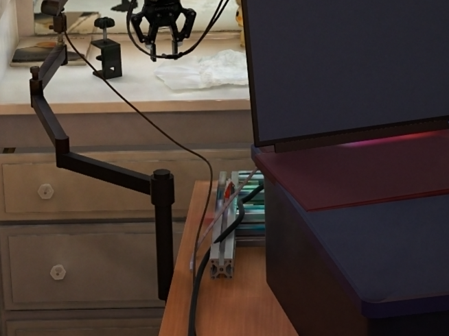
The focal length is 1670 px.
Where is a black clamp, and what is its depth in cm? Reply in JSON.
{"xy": [108, 57], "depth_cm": 347.1}
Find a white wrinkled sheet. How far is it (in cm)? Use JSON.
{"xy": [201, 77], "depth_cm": 346.5}
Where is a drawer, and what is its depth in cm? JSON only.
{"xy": [50, 258], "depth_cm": 345.0}
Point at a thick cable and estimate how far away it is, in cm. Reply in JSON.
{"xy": [194, 295], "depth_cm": 259.0}
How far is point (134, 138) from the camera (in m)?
3.384
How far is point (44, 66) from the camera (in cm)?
315.1
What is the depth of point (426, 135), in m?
2.619
